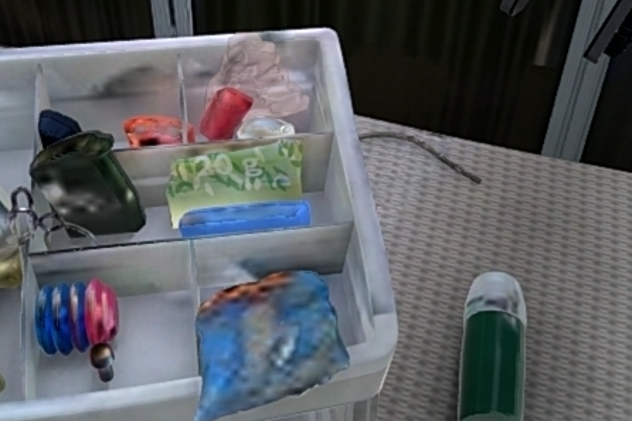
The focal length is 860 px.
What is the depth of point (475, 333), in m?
0.515
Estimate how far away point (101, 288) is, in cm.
29.9
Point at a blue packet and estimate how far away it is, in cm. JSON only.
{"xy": [268, 333], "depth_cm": 28.4}
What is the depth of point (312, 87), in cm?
38.6
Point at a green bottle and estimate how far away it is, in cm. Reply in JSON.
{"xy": [485, 362], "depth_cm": 49.7}
